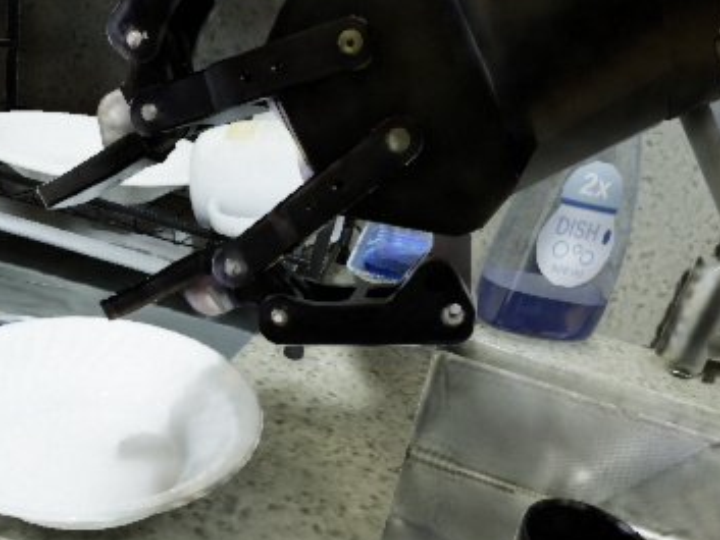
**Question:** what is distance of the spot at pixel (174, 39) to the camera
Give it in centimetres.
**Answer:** 18.9 centimetres

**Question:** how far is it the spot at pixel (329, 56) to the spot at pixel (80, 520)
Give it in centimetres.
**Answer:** 21.9 centimetres

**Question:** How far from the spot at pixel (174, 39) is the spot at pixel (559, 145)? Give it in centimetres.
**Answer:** 10.9 centimetres

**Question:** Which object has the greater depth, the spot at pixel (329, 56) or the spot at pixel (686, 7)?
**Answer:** The spot at pixel (329, 56)

